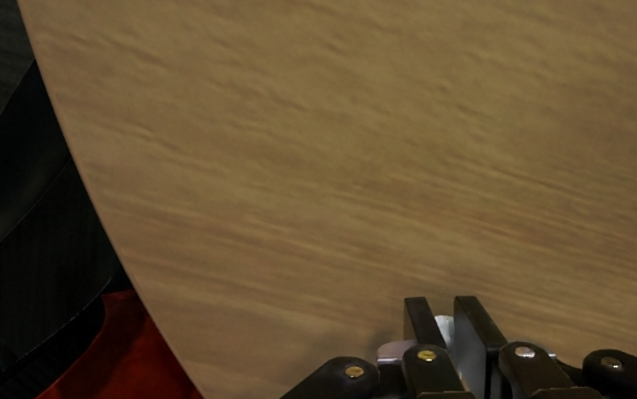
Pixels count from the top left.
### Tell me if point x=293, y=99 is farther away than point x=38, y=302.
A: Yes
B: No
B

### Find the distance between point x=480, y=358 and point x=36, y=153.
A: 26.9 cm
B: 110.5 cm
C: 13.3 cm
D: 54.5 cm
A

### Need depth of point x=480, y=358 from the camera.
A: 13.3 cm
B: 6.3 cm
A

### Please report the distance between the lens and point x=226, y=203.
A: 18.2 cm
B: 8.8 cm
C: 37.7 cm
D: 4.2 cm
A

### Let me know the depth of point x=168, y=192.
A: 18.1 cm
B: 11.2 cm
A

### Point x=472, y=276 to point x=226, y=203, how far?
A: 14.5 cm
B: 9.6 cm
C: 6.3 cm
B

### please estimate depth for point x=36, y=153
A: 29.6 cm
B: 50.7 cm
A

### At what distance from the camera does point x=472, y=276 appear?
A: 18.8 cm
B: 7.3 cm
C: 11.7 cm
A

